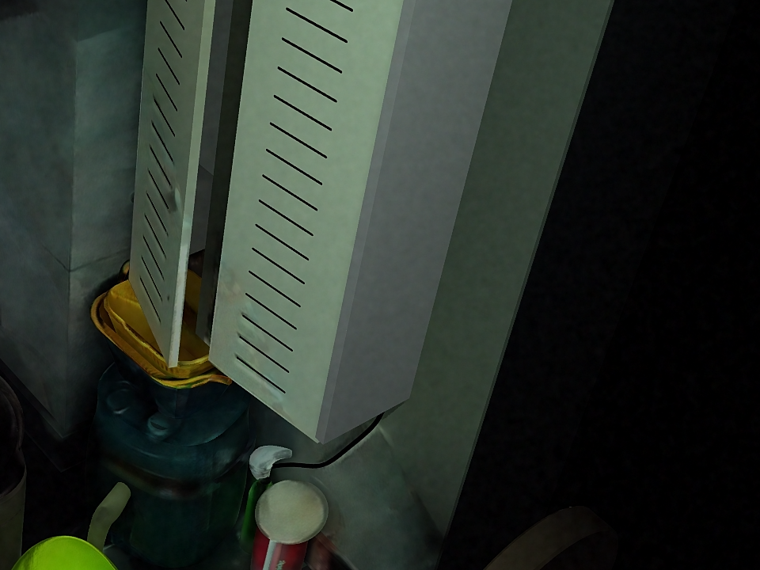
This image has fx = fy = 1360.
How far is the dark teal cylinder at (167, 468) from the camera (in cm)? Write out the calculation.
True span ≈ 24.1 cm
Edge pixels: (86, 456), (246, 481)
Apparent span = sqrt((246 - 86)^2 + (481 - 456)^2) = 162 px
Depth = focal length * true span / apparent span = 1360 * 24.1 / 162 = 202.3 cm
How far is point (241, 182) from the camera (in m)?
1.58
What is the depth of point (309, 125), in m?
1.46
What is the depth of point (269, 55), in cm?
146.2
